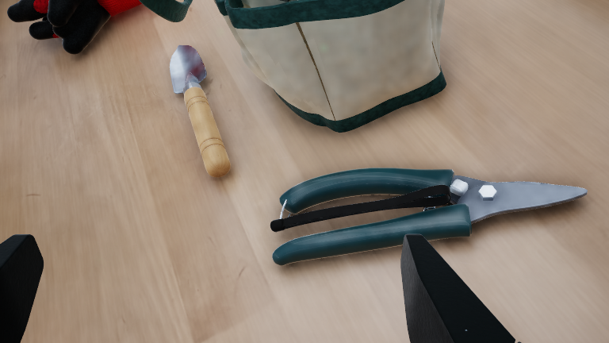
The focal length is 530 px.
Tell me which of the pruning shears at (388, 180) and the garden trowel at (182, 60) sits nearer to the lens. Reply in plain English.
The pruning shears.
what's the real distance the garden trowel at (182, 60) to the pruning shears at (388, 180)
Reply in plain English.
Estimated: 0.238 metres.
Find the depth of pixel (5, 181). Reply in plain English.
Estimated at 0.412 metres.
Could you work out the distance between pixel (183, 308) and pixel (310, 12)? Reply in plain English.
Straight line: 0.175 metres.
Need depth of pixel (183, 308) from the camera. Reply in plain English.
0.297 metres or so.
